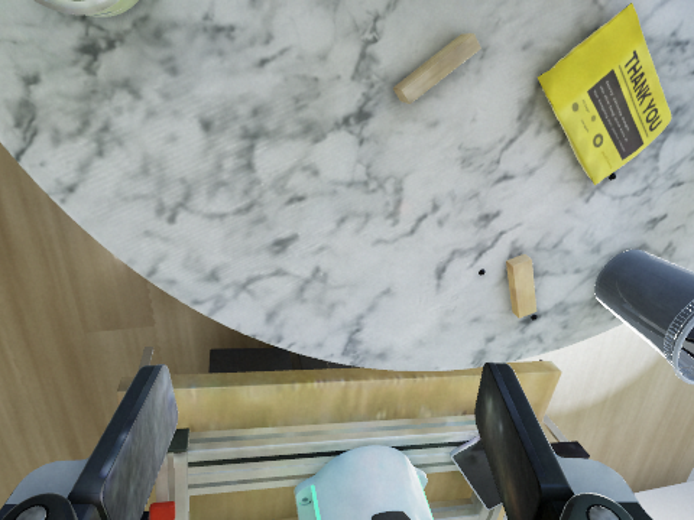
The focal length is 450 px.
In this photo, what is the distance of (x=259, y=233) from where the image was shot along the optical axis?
43.9 centimetres

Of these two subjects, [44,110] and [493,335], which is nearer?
[44,110]

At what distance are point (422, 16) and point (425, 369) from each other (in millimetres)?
389

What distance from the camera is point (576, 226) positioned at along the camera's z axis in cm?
52.3

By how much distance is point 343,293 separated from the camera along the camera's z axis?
0.491 m

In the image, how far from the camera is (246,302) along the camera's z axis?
0.468 meters

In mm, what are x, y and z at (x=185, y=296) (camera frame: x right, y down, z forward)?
(-161, 37, 450)

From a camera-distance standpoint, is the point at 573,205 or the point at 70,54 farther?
the point at 573,205

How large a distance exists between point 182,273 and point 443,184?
27.4 centimetres

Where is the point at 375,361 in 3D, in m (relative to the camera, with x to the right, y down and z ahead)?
(0.034, 0.122, 0.542)

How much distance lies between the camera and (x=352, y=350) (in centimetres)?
52.7

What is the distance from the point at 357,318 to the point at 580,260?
27.7cm

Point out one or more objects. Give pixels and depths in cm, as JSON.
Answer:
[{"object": "yellow flat package", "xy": [619, 87], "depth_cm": 44.0}, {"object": "wooden block", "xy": [420, 81], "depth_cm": 38.8}, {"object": "plastic container", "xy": [673, 295], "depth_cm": 46.9}]

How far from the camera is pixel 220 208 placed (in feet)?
1.377

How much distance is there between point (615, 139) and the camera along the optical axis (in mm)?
467

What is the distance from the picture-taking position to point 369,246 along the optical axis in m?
0.473

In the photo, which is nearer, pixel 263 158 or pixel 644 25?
pixel 263 158

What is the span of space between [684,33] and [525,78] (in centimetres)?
17.1
